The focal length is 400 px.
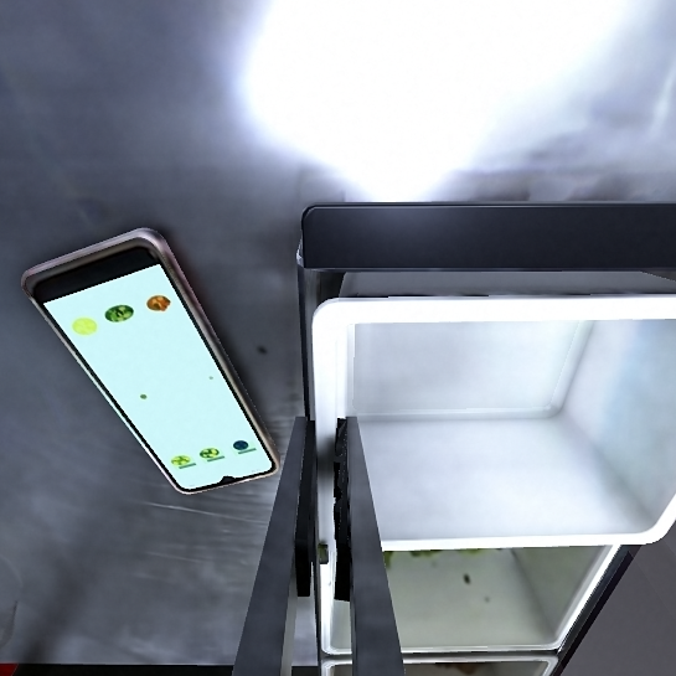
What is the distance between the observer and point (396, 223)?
107 mm

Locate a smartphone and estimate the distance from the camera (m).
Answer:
[176,391], 0.224 m

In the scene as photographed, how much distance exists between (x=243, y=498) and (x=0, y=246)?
20.7 cm

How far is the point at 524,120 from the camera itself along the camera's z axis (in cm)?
17.2

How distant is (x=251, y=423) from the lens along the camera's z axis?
0.24 m

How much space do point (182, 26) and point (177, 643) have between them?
48.9 centimetres

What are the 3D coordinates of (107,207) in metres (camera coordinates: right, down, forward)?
(-0.108, -0.060, 0.187)

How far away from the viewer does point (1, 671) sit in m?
1.14

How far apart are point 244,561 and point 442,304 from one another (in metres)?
0.31

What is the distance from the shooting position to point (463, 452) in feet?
0.61

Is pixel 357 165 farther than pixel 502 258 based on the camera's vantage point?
Yes

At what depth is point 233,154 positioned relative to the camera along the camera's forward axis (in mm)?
177

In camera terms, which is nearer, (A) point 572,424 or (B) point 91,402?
(A) point 572,424

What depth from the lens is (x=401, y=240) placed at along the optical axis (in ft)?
0.36

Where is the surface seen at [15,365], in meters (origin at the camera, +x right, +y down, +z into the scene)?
(-0.186, 0.016, 0.228)

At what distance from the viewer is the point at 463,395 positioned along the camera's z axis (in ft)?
0.66

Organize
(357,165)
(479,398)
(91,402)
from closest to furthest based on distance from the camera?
(357,165)
(479,398)
(91,402)

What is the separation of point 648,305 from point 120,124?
203 mm
